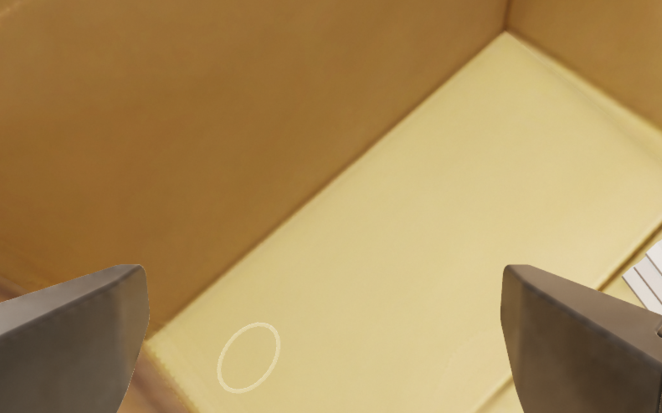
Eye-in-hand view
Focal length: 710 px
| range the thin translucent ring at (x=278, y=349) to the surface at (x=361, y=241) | 7.9 cm. |
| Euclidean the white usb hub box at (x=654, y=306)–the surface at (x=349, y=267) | 16.8 cm. |
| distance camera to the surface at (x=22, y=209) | 26.2 cm. |
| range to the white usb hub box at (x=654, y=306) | 37.5 cm. |
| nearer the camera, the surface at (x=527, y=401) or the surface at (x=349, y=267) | The surface at (x=527, y=401). |
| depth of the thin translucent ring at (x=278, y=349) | 38.8 cm. |
